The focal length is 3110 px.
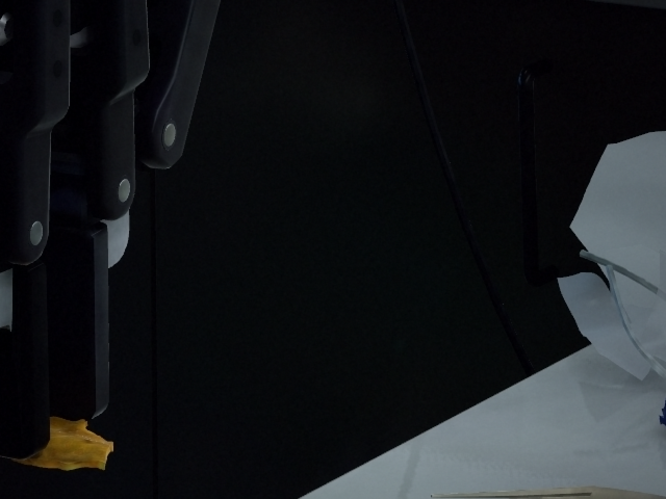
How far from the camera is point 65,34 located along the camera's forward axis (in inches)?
21.56

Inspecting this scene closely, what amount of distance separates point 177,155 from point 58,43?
6.1 cm

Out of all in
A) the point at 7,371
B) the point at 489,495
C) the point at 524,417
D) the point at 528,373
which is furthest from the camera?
the point at 528,373

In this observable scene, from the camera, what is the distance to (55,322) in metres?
0.589

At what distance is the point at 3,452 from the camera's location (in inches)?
22.52

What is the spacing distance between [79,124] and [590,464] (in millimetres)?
412

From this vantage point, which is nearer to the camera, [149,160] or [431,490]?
[149,160]

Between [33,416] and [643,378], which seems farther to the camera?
[643,378]

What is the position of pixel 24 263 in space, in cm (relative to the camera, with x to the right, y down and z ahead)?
(-5.5, 0.3, 55.5)

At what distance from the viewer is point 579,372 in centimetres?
106.1

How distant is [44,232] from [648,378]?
20.62 inches

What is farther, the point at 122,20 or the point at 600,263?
the point at 600,263

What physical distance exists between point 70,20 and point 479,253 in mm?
638

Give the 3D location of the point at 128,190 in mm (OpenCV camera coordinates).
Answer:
(-38, -11, 584)

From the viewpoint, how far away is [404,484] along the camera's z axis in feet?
3.116

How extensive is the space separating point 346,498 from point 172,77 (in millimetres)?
360

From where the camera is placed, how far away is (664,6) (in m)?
1.910

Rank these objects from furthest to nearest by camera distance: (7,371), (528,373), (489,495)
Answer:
(528,373)
(489,495)
(7,371)

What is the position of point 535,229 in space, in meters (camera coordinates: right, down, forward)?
(0.129, -0.013, 1.983)

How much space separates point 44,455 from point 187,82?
0.259 feet

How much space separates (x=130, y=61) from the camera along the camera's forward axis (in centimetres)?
57.1

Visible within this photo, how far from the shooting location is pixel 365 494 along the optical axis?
942mm

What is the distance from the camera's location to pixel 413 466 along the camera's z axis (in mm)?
967
